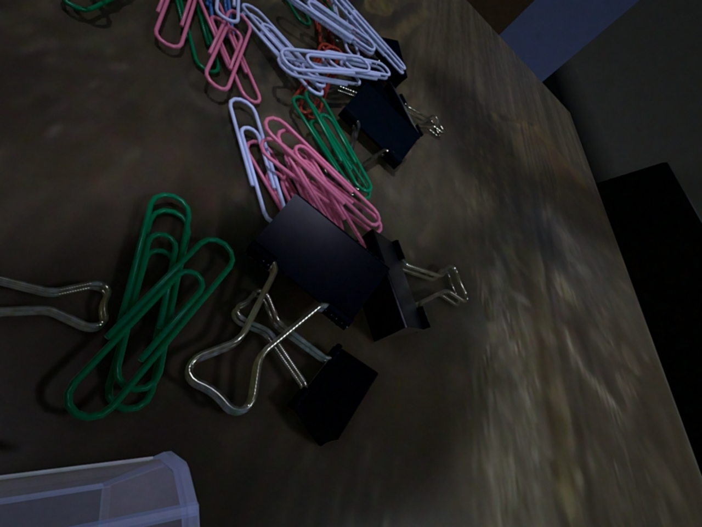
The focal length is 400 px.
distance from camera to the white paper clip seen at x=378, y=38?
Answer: ~0.192 metres.
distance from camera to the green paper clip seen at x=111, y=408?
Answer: ~0.070 metres.
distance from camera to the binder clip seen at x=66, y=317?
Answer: ~0.073 metres.
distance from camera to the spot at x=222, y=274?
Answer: ~0.095 metres.
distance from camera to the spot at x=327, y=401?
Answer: ~0.095 metres.
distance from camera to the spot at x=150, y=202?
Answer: ~0.094 metres.
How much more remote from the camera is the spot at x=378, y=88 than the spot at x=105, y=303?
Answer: ~0.106 metres.
